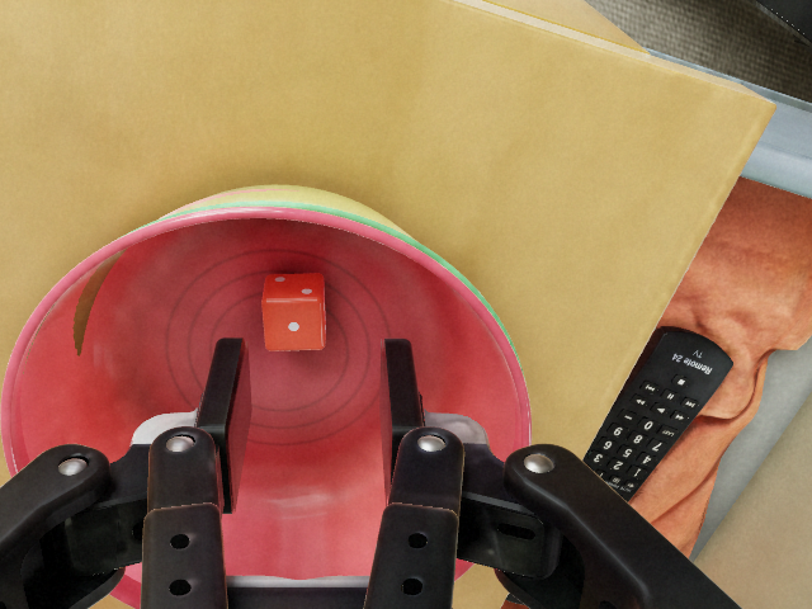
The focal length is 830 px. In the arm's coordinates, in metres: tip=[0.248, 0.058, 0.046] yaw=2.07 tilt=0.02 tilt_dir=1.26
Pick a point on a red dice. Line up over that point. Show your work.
Red dice: at (302, 327)
Where the gripper would land: (316, 344)
Offset right in the picture ~ -0.003 m
Offset up in the picture ~ 0.005 m
Picture right, in the arm's axes = (cos(yaw), sin(yaw)) = (cos(2.07), sin(2.07)) = (-0.479, 0.878)
Picture up, in the arm's axes = (-sin(yaw), cos(yaw)) = (-0.878, -0.479)
Move = offset right * picture right + offset up * picture up = -0.003 * (-0.479, 0.878) + 0.005 * (-0.878, -0.479) = (-0.003, -0.005) m
New position = tip + move = (0.248, 0.058) + (-0.003, -0.005) = (0.245, 0.053) m
Distance to move = sqrt((-0.003)**2 + (-0.005)**2) = 0.006 m
Lined up to begin with (within 0.02 m)? 0.006 < 0.02, so yes
